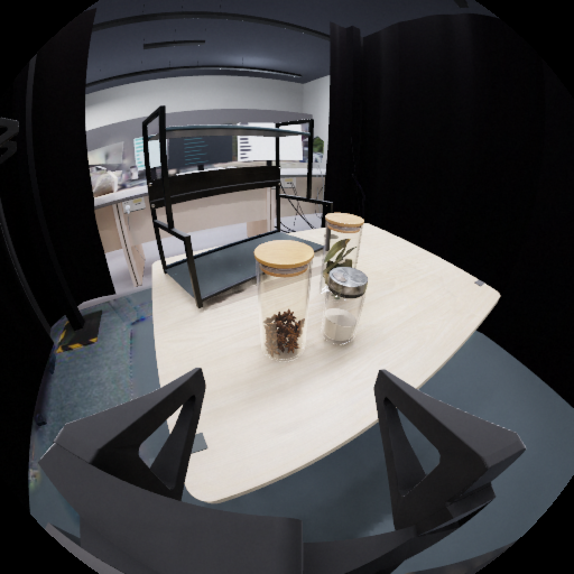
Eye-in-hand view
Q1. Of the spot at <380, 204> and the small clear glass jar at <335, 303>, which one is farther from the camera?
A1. The spot at <380, 204>

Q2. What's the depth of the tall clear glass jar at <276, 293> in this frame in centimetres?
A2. About 25.9 centimetres

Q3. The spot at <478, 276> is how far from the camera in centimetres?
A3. About 112.6 centimetres

